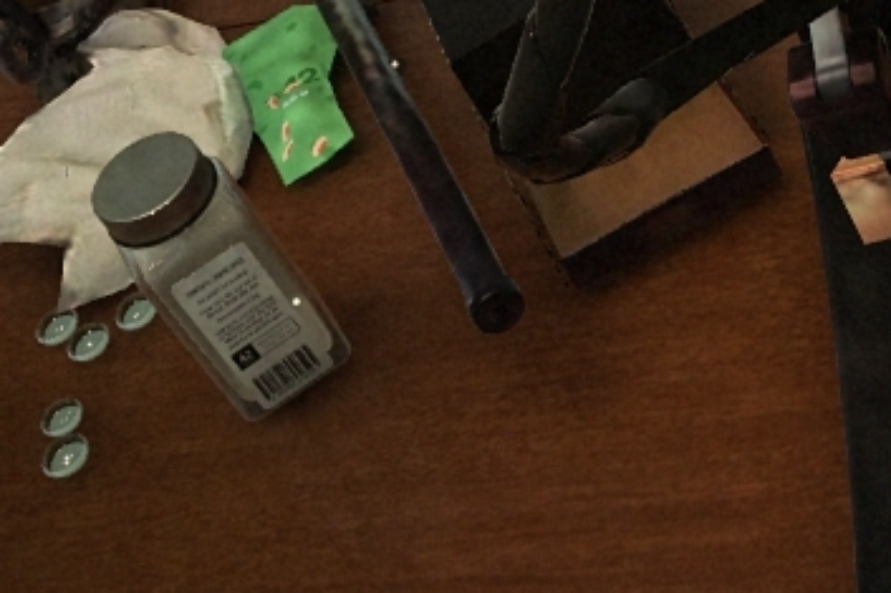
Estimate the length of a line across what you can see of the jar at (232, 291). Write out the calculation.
Real size: about 4.8 cm
Opposite edges: (176, 333), (287, 251)
Size in pixels = sqrt((287 - 176)^2 + (333 - 251)^2) = 138 px
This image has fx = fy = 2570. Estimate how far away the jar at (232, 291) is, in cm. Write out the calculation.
Depth = focal length * real size / size in pixels = 2570 * 4.8 / 138 = 89.4 cm
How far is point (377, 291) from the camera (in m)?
0.95
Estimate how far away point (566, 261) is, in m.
0.89
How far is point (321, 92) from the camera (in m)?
1.03
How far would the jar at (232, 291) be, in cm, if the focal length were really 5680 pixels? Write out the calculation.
Depth = focal length * real size / size in pixels = 5680 * 4.8 / 138 = 197.6 cm
